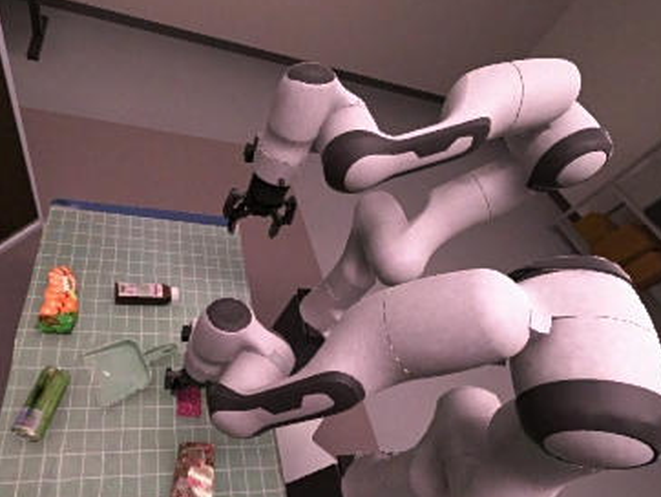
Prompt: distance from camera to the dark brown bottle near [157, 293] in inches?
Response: 34.8 inches

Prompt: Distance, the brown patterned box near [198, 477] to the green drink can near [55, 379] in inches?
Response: 14.1 inches

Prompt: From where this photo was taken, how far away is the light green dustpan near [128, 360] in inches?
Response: 30.3 inches

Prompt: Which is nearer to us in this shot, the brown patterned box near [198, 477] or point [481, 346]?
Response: point [481, 346]

